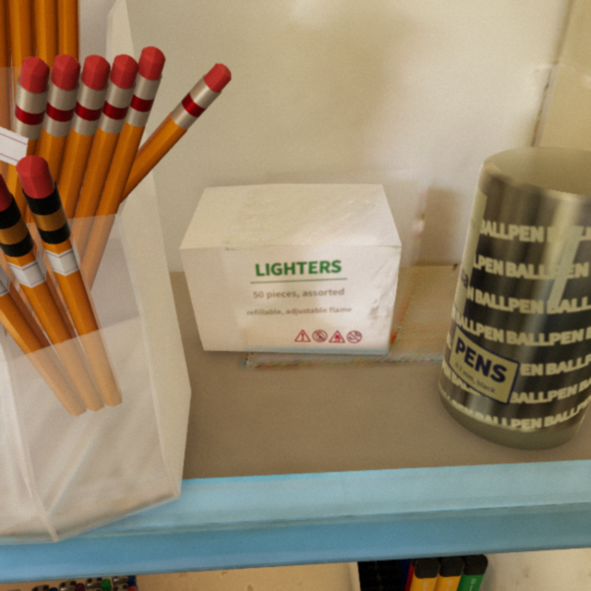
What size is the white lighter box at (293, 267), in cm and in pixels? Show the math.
True size ≈ 13.9 cm
Edge pixels: (182, 264), (398, 270)
Size in the image = sqrt((398 - 182)^2 + (270 - 264)^2) = 216 px
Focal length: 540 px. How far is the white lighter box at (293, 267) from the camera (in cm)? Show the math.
Distance from the camera = focal length * true size / size in the image = 540 * 13.9 / 216 = 34.8 cm
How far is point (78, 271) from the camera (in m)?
0.181
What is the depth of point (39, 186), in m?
0.145
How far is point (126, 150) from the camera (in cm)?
17.2
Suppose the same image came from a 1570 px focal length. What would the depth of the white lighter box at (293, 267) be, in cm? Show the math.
Distance from the camera = focal length * true size / size in the image = 1570 * 13.9 / 216 = 101.0 cm
